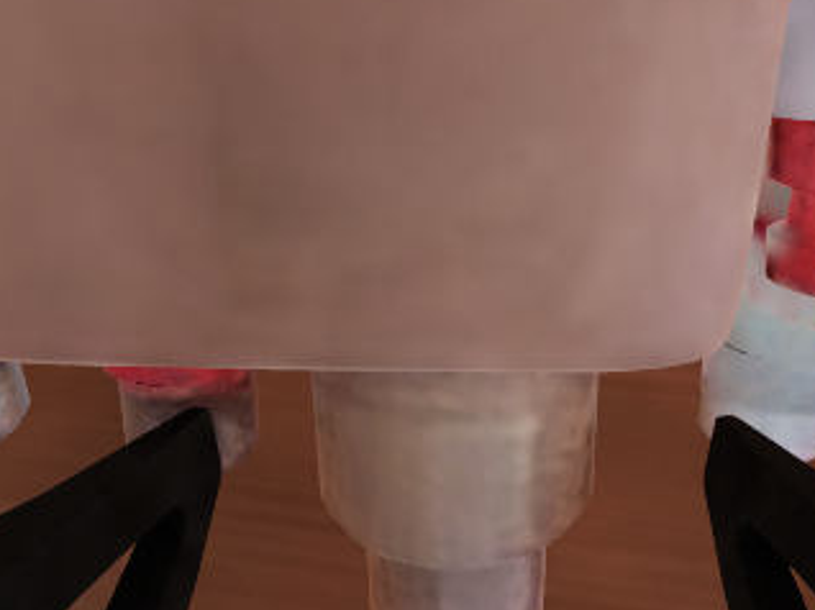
### Work out how far the gripper fingertips are from point (806,331). Answer in a sentence.
It measures 10.5cm.

